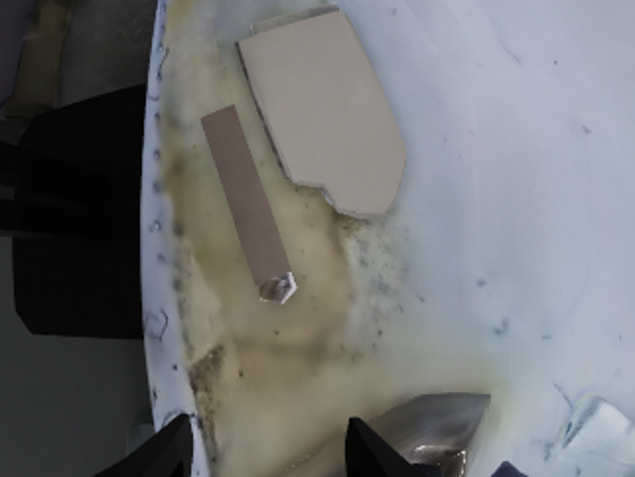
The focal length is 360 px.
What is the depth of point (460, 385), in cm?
21.8
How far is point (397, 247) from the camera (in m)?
0.22
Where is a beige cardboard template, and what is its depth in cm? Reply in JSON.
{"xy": [312, 129], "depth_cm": 21.3}
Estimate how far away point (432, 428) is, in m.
0.20
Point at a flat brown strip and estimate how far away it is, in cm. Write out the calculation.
Position in the image: (231, 160)
Edge pixels: (231, 212), (268, 200)
Size in pixels = sqrt((268 - 231)**2 + (212 - 200)**2) = 39 px
Physical size ~ 2.5 cm
Depth = focal length * physical size / size in pixels = 360 * 2.5 / 39 = 23.1 cm
